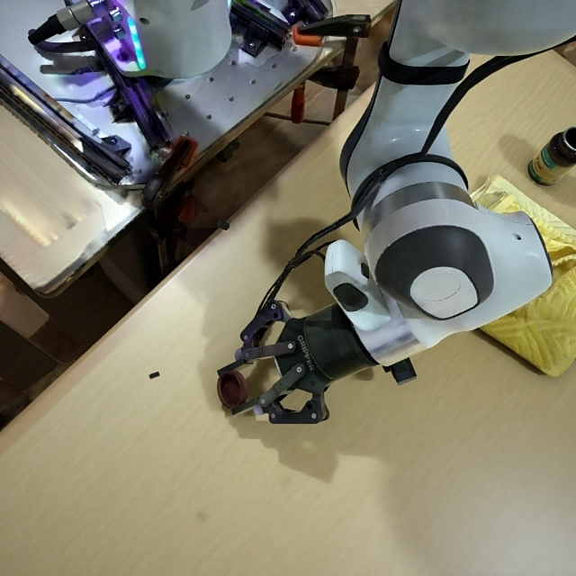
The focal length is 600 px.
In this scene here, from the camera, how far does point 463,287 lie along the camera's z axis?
0.470 metres

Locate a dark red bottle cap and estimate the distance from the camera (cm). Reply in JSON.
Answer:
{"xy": [226, 390], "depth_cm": 67.6}

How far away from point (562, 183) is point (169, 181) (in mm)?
535

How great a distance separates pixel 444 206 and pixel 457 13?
170 mm

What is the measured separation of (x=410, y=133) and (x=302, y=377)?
0.869ft

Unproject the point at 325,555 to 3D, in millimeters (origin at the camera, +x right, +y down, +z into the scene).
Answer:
(41, 293, 654)

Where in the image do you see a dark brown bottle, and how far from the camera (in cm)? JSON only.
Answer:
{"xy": [561, 161], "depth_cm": 76.6}

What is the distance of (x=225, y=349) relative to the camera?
713 mm

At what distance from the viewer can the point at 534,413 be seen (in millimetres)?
727

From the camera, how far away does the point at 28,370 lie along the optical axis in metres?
1.423

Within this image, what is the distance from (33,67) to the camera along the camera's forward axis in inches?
30.96

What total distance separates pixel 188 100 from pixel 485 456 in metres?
0.584

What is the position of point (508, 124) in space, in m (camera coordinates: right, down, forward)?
(0.315, -0.233, 0.853)

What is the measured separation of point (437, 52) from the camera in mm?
433

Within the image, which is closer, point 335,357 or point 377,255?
point 377,255

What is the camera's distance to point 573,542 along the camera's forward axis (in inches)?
27.00

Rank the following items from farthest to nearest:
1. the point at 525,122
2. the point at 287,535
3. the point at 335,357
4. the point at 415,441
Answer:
1. the point at 525,122
2. the point at 415,441
3. the point at 287,535
4. the point at 335,357

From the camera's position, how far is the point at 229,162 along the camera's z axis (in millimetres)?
1646

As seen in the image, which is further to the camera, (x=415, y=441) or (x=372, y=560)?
(x=415, y=441)
